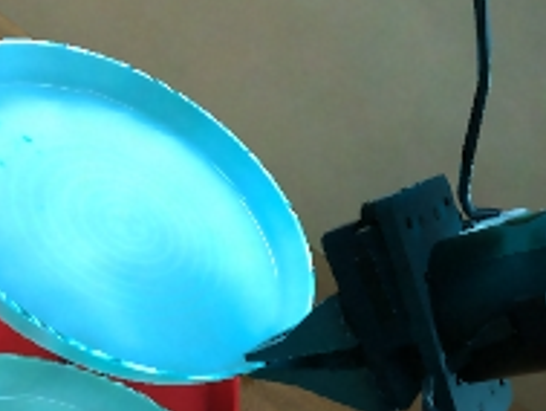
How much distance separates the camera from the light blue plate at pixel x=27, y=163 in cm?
31.9 centimetres

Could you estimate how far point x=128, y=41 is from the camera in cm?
66.6 centimetres

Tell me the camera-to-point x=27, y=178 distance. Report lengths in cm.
31.4 centimetres

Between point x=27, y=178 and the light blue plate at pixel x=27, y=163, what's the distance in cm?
0.9 centimetres

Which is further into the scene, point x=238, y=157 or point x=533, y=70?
Point x=533, y=70

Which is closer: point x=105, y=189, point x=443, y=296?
Point x=443, y=296

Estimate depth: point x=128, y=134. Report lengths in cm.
37.5 centimetres

